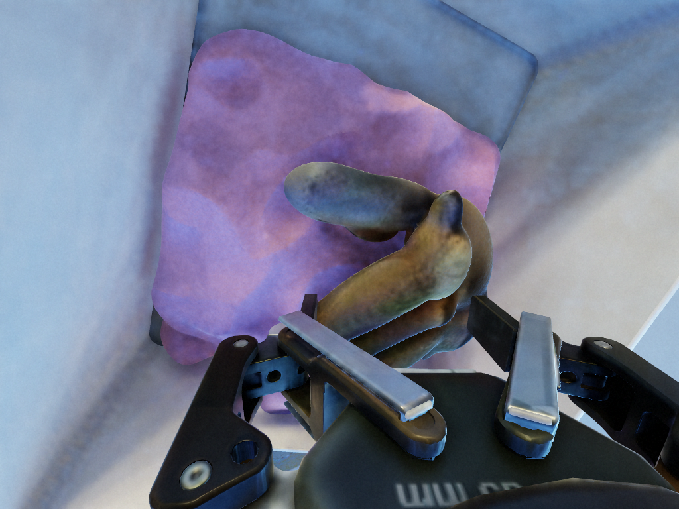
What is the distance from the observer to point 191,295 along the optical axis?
0.19 m

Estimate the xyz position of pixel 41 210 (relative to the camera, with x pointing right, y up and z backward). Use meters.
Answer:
(-0.118, 0.017, -0.112)

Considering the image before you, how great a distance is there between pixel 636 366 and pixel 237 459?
12.6cm

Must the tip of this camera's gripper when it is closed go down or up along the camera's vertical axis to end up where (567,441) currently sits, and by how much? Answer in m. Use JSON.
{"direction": "down", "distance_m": 0.018}

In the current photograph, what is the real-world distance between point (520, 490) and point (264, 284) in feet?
0.55

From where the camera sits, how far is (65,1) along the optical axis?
98mm

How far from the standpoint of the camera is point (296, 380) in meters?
0.11

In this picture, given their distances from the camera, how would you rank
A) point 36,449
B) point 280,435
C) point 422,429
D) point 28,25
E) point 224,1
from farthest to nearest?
point 280,435 → point 224,1 → point 36,449 → point 28,25 → point 422,429

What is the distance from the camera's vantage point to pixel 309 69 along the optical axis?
0.573ft

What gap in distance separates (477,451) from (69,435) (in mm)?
236

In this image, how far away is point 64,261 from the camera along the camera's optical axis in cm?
13.2

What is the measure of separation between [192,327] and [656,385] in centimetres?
24.5

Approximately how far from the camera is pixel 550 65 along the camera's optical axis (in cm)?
23.4

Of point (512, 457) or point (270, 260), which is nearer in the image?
point (512, 457)

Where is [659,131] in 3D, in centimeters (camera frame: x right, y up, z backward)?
(18.2, 7.0, -16.1)

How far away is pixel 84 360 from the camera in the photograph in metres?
0.17

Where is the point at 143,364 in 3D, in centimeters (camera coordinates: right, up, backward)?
(-17.4, -9.8, -25.0)

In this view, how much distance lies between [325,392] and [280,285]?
0.366 ft

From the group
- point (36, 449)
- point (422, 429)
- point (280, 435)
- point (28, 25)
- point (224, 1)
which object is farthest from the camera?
point (280, 435)

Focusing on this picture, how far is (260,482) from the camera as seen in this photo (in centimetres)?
6.1

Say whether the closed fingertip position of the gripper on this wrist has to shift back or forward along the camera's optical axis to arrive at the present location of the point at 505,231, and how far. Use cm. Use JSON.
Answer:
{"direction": "forward", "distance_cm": 7.2}

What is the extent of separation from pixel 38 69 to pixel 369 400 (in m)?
0.15

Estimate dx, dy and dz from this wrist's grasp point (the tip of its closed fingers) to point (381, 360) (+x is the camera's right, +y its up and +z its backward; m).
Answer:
(-0.003, -0.041, -0.014)

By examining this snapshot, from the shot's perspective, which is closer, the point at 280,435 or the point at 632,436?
the point at 632,436

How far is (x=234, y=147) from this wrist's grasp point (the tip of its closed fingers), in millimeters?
134

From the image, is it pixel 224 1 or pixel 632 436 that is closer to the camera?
pixel 632 436

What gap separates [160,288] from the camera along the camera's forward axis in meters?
0.19
